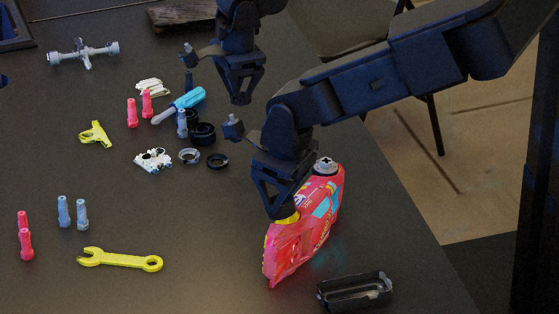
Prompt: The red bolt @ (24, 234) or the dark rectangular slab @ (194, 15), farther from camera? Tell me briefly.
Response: My answer is the dark rectangular slab.

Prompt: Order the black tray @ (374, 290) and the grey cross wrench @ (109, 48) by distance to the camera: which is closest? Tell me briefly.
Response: The black tray, it seems.

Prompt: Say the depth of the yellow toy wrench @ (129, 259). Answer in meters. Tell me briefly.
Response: Roughly 2.38 m from the viewpoint.

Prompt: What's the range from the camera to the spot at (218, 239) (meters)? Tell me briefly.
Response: It's roughly 2.43 m from the lens.

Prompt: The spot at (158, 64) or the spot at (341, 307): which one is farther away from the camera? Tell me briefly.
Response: The spot at (158, 64) is farther.

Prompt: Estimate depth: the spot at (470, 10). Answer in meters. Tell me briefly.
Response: Approximately 2.01 m.

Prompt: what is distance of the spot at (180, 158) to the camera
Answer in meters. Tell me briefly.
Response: It's 2.61 m away.

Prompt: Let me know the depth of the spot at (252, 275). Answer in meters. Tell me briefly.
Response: It's roughly 2.35 m from the lens.

